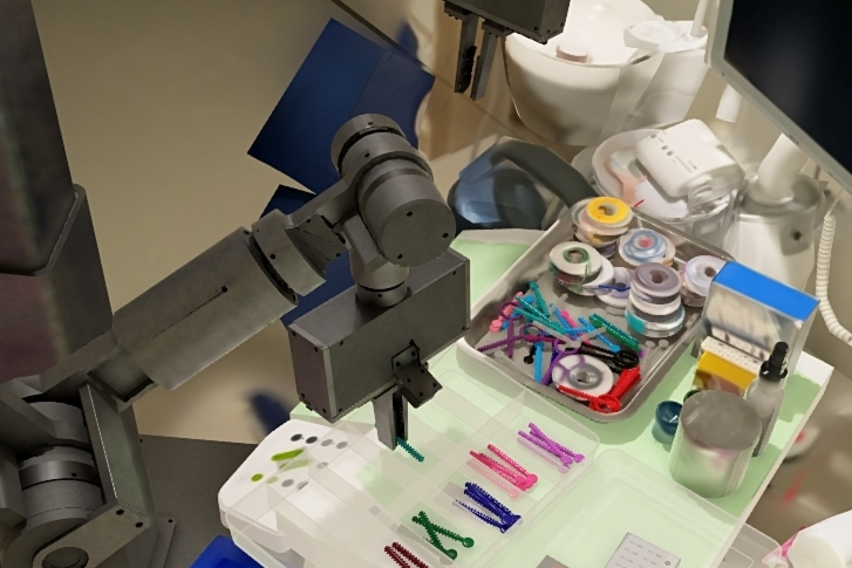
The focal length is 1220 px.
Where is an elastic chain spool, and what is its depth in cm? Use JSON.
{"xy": [614, 212], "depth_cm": 135.4}
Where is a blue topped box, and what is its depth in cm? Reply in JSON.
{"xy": [750, 324], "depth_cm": 121.8}
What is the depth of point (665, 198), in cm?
187.2
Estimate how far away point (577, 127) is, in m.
2.054
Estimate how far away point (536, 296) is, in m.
1.307
